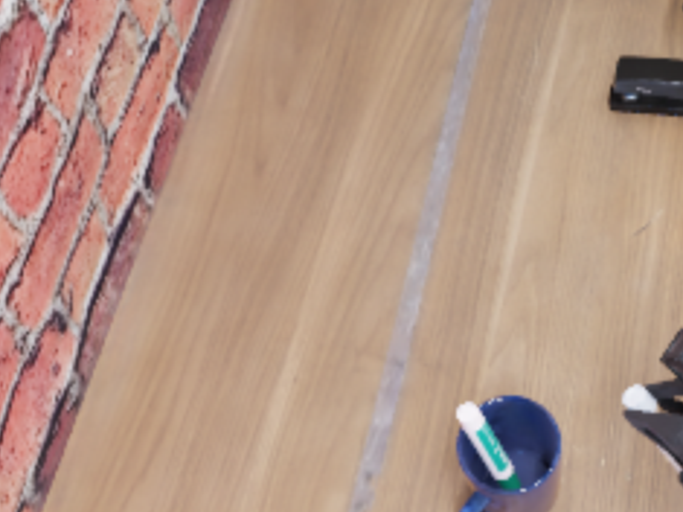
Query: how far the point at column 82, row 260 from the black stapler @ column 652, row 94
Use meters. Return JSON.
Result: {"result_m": 0.53}
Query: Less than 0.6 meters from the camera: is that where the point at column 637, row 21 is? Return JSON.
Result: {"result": false}
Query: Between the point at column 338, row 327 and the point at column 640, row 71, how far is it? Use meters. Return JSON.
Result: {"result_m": 0.36}
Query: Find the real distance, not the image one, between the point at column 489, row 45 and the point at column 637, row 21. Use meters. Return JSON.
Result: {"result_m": 0.15}
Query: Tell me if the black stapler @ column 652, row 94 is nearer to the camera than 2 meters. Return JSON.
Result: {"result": true}
